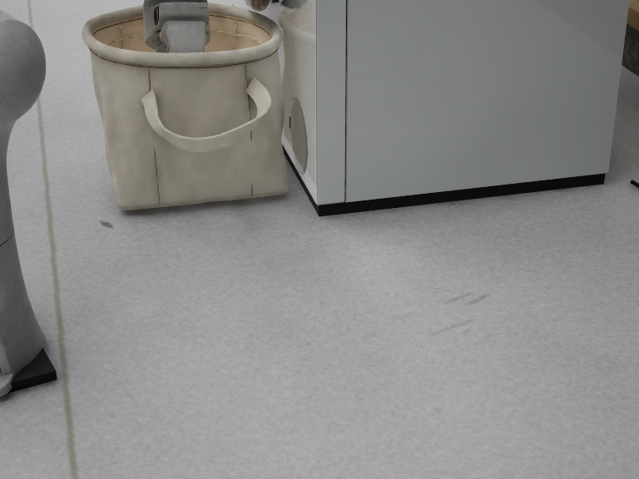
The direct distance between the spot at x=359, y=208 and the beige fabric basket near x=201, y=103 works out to 0.8 ft.
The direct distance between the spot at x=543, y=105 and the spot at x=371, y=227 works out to 0.9 ft.
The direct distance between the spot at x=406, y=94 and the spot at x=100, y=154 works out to 1.6 ft.
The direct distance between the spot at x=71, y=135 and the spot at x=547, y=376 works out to 2.9 ft.
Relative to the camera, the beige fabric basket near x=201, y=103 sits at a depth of 4.8 ft.
